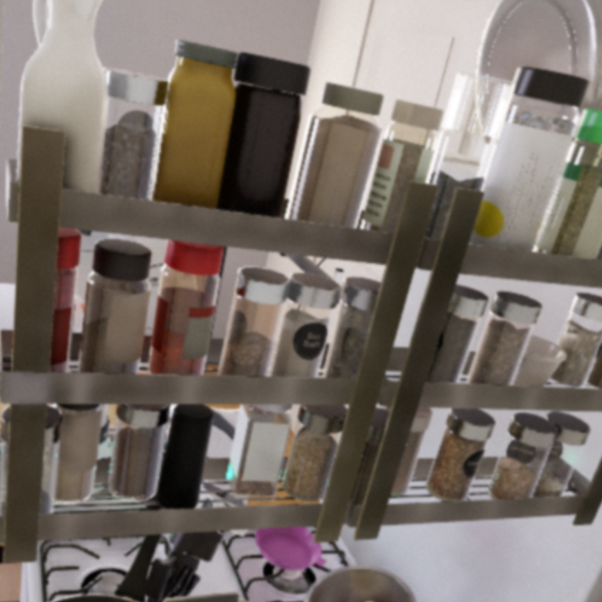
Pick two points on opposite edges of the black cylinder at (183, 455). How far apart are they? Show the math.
True span ≈ 3.5 cm
Edges: (165, 452), (206, 460)
Apparent span = √((206 − 165)² + (460 − 452)²) = 42 px
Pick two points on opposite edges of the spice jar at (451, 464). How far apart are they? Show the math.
True span ≈ 4.4 cm
Edges: (434, 458), (476, 473)
Apparent span = √((476 − 434)² + (473 − 458)²) = 45 px
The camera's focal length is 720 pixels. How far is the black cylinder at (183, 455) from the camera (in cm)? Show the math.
Distance = focal length × true span ÷ apparent span = 720 × 3.5 ÷ 42 = 60.0 cm
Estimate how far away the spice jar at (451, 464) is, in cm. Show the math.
Distance = focal length × true span ÷ apparent span = 720 × 4.4 ÷ 45 = 70.4 cm
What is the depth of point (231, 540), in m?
1.351
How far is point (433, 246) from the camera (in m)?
0.560
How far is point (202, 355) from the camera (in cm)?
55.8
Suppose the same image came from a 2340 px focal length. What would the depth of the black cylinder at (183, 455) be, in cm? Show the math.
Distance = focal length × true span ÷ apparent span = 2340 × 3.5 ÷ 42 = 195.0 cm
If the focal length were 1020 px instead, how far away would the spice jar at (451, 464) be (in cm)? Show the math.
Distance = focal length × true span ÷ apparent span = 1020 × 4.4 ÷ 45 = 99.7 cm
